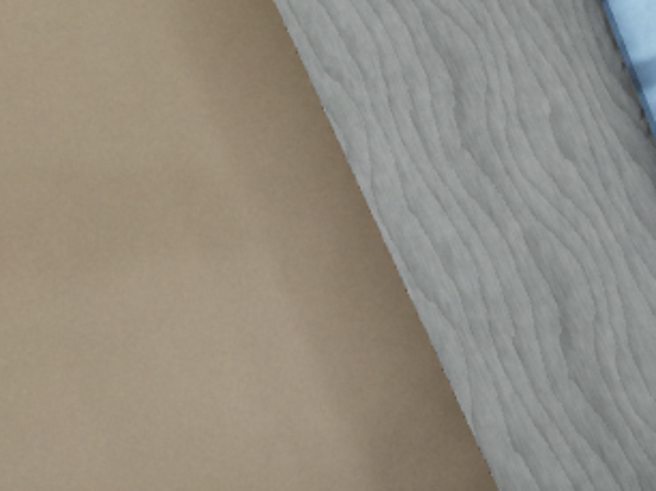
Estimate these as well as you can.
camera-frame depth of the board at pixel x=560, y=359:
22 centimetres
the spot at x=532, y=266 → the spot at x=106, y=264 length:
18 centimetres
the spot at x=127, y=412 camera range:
33 centimetres
